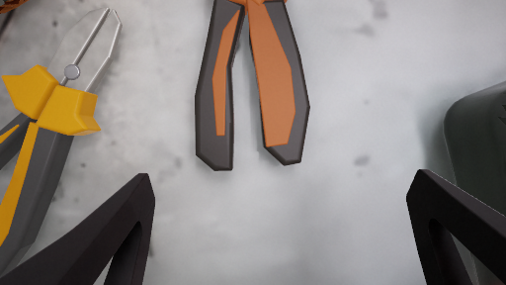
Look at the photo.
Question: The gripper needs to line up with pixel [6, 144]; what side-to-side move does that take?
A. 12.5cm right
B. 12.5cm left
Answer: B

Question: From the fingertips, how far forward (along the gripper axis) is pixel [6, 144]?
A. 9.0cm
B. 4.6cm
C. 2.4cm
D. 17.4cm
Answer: B

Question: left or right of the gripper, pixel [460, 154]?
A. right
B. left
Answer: A

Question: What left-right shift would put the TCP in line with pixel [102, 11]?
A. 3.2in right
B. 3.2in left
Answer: B

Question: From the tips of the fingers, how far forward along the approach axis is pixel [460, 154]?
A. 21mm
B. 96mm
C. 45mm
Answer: C

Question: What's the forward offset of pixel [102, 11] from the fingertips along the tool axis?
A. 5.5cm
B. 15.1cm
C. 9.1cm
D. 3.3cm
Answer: C

